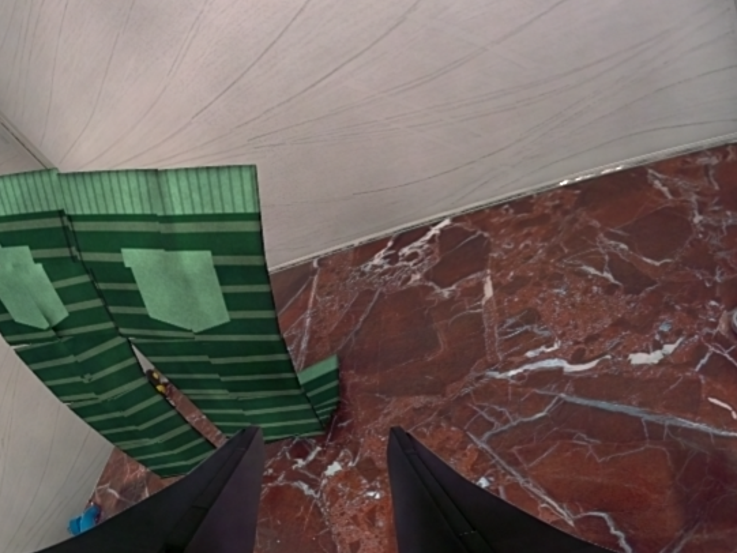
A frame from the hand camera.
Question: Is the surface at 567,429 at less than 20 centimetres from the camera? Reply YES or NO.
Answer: NO.

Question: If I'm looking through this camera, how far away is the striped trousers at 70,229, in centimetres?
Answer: 27.1 centimetres.

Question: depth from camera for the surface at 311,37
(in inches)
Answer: 20.6 inches.

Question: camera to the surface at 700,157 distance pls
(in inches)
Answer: 17.4 inches.

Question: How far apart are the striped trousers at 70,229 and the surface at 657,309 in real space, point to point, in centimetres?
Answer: 50.8 centimetres.

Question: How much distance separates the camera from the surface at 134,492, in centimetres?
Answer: 60.5 centimetres.

